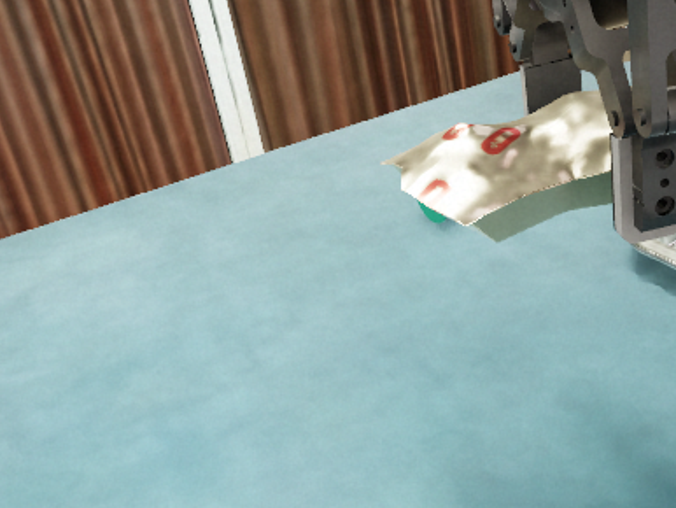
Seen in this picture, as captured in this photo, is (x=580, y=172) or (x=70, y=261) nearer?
(x=580, y=172)

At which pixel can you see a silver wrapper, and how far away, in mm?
[554,142], 317 mm

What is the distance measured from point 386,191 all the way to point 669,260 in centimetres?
24.4

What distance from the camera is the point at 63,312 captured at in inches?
24.04

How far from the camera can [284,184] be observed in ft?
2.408

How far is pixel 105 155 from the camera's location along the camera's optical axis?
33.07 inches

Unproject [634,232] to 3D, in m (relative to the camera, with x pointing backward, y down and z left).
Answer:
(-0.296, -0.007, -0.096)

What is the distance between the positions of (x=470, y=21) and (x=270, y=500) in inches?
26.80

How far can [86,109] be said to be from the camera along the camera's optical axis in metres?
0.818

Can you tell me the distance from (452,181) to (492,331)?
0.209 metres

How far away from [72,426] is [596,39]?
351 mm

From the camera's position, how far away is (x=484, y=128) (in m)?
0.322

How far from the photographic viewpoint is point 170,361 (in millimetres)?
533

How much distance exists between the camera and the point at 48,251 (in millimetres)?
705

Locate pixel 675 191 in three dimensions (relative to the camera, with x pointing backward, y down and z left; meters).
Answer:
(-0.284, -0.019, -0.104)

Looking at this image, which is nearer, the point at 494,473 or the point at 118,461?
the point at 494,473

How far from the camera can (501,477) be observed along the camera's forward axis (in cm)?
40.2

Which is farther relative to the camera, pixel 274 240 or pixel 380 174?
pixel 380 174
